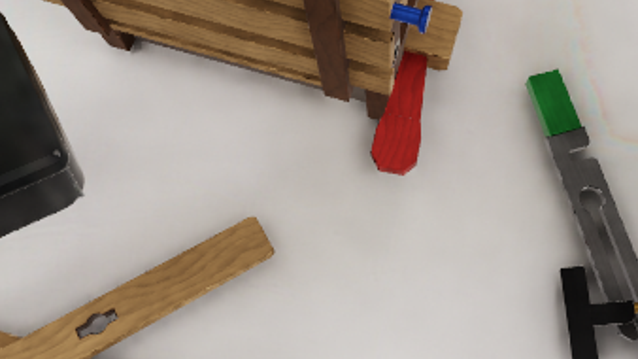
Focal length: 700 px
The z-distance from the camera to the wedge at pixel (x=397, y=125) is 33.2 cm.
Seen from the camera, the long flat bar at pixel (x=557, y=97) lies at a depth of 35.4 cm.
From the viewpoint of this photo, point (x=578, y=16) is 37.8 cm away.
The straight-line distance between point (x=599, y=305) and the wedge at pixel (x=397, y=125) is 12.7 cm.
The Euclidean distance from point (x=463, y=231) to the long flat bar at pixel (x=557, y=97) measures 8.7 cm.
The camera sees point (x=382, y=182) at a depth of 36.2 cm.
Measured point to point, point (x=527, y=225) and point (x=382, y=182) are 7.7 cm apart.
